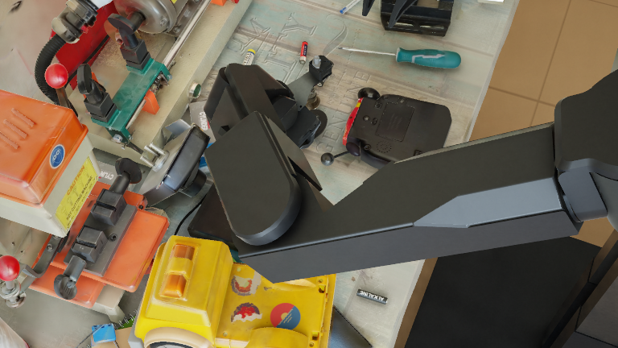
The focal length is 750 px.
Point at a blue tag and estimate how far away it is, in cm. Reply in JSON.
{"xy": [100, 337], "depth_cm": 101.1}
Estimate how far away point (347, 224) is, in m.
0.703
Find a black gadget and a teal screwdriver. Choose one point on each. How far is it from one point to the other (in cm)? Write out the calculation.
Black gadget: at (399, 122), depth ≈ 116.7 cm
Teal screwdriver: at (418, 57), depth ≈ 126.3 cm
Offset across the image ≈ 12.4 cm
Depth offset = 126.3 - 116.7 = 9.6 cm
Distance = √(offset across the image² + depth offset²) = √(12.4² + 9.6²) = 15.7 cm
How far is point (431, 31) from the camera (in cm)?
130.9
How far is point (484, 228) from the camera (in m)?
0.652
